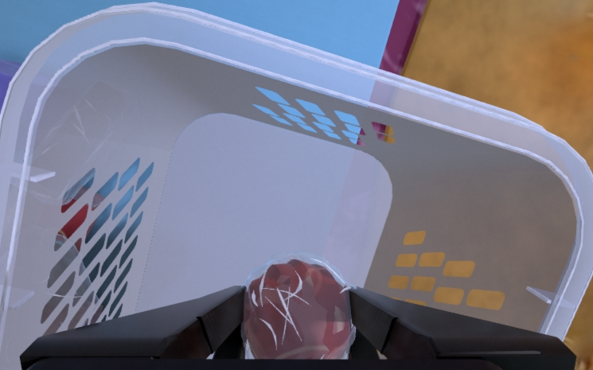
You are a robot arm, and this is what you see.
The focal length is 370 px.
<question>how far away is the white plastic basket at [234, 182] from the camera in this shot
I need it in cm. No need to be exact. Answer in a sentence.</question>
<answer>From the lens, the white plastic basket at [234, 182] is about 24 cm away.</answer>
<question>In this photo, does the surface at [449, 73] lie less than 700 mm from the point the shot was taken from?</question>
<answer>Yes</answer>
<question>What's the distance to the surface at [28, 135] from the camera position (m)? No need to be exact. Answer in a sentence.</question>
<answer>The camera sees the surface at [28, 135] at a depth of 0.10 m.</answer>
